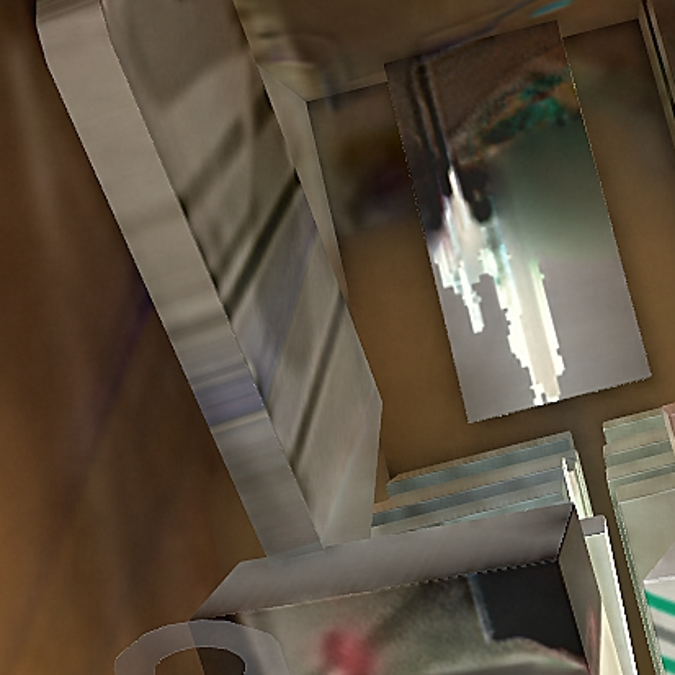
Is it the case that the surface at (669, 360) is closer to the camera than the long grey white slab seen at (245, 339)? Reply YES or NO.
NO
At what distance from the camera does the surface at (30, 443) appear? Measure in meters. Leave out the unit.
0.244
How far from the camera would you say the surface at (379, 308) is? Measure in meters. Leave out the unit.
0.534
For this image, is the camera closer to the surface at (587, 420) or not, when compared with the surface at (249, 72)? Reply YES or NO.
NO
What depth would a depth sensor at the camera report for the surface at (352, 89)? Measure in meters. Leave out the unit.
0.533
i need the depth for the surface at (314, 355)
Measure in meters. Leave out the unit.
0.308
